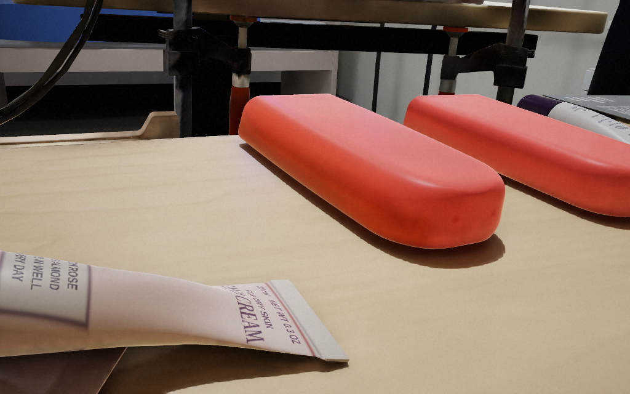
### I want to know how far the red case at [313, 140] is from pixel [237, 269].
5.9 centimetres

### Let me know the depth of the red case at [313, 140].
16.7 centimetres

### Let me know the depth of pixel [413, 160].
14.5 centimetres

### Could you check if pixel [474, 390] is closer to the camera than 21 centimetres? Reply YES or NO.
YES

